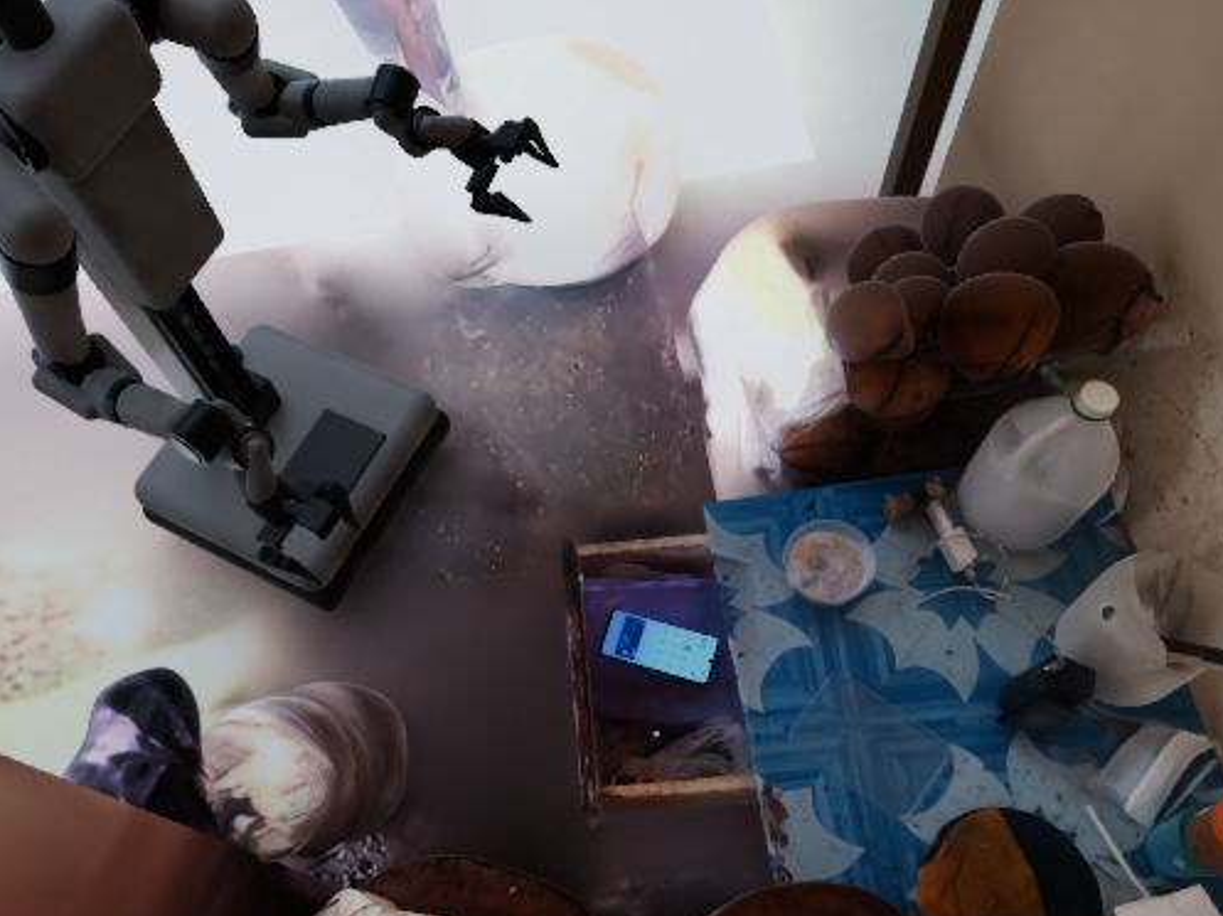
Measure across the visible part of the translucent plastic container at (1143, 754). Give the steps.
Actual size ≈ 11.8 cm
Edge pixels: (1120, 807), (1180, 729)
Apparent size = √((1180 - 1120)² + (807 - 729)²) = 98 px
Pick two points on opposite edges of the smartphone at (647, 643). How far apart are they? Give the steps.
Actual size ≈ 15.5 cm
Edge pixels: (605, 631), (713, 662)
Apparent size = √((713 - 605)² + (662 - 631)²) = 112 px
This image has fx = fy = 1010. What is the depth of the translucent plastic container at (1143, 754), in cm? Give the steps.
Distance = focal length · actual size / apparent size = 1010 · 11.8 / 98 = 121.6 cm
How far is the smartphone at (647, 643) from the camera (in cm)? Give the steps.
Distance = focal length · actual size / apparent size = 1010 · 15.5 / 112 = 139.8 cm
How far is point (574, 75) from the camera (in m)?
2.28
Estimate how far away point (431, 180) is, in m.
2.24
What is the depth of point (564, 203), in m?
2.18
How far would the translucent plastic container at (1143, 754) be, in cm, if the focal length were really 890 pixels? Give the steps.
Distance = focal length · actual size / apparent size = 890 · 11.8 / 98 = 107.2 cm
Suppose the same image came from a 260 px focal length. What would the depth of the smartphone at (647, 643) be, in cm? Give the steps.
Distance = focal length · actual size / apparent size = 260 · 15.5 / 112 = 36.0 cm
